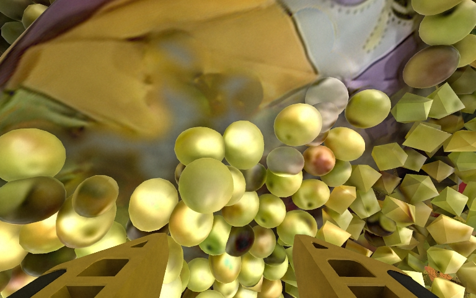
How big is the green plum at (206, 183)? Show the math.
Physical size ≈ 3.9 cm
Edge pixels: (206, 157), (206, 213)
Size in the image = 213 − 157 = 56 px
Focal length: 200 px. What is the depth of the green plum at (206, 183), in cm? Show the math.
Distance from the camera = focal length × physical size / size in the image = 200 × 3.9 / 56 = 13.9 cm
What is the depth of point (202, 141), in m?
0.148
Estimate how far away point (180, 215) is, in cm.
15.0
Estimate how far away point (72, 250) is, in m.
0.160
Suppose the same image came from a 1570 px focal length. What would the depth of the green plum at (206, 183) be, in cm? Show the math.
Distance from the camera = focal length × physical size / size in the image = 1570 × 3.9 / 56 = 109.3 cm
